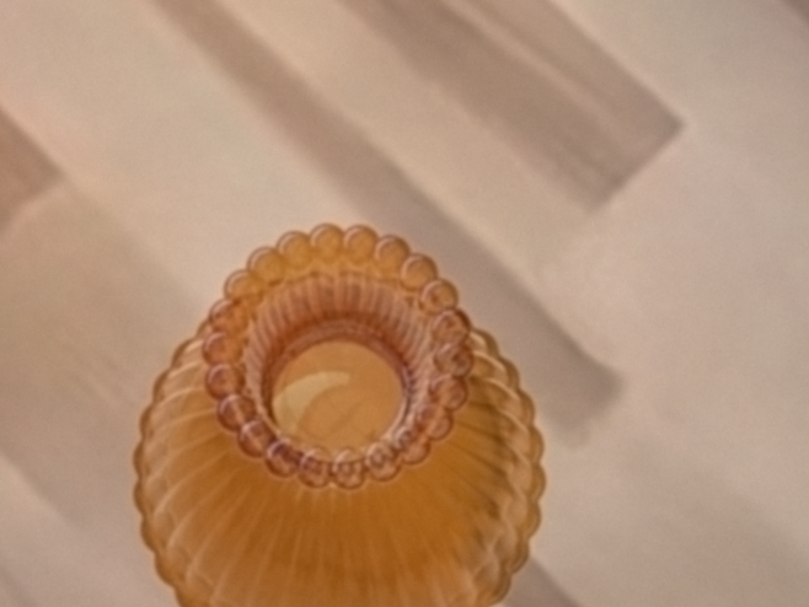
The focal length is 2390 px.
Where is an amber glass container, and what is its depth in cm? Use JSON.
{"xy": [367, 419], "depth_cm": 35.1}
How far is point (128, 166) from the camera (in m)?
0.43
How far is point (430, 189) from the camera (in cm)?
43.1
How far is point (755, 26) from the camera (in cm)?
44.1
